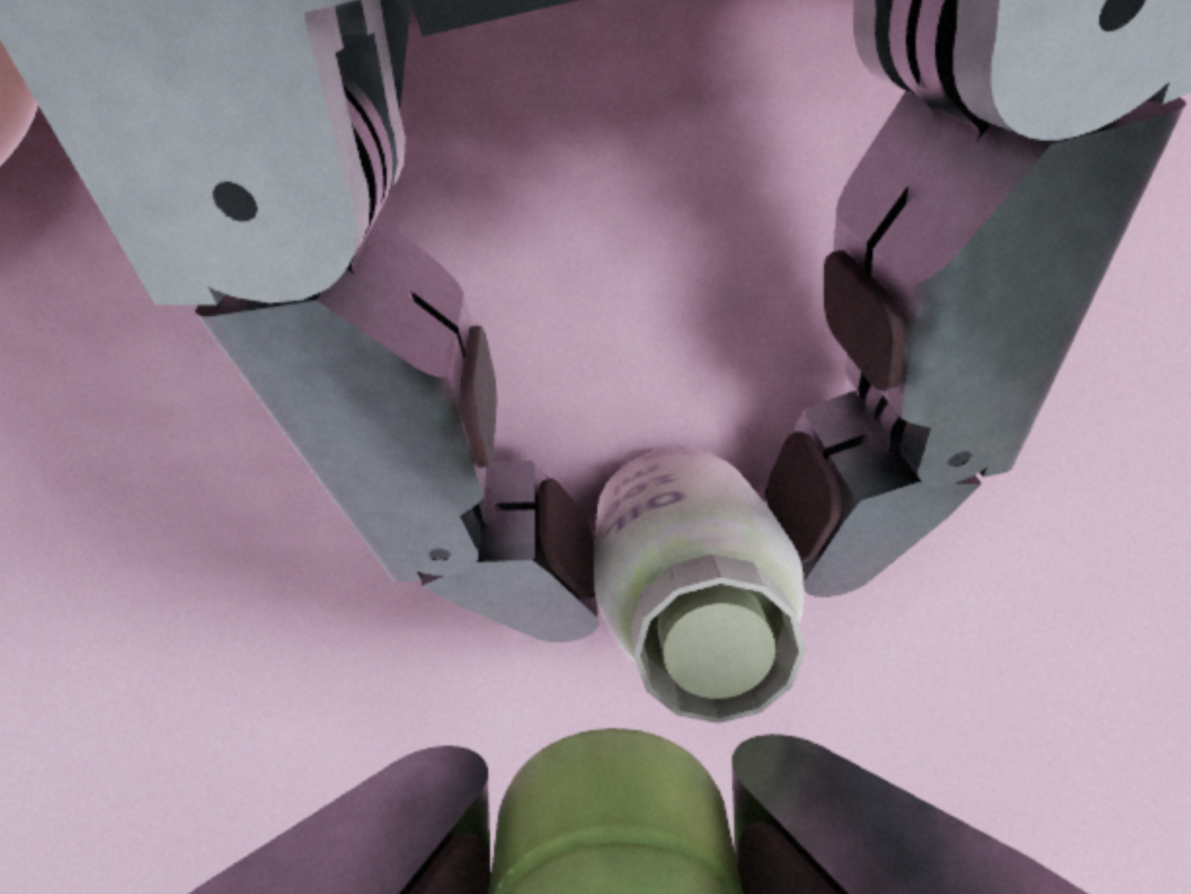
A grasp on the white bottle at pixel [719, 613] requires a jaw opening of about 5.0 cm.
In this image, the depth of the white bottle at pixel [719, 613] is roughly 11.0 cm.
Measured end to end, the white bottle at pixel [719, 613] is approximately 7.6 cm.
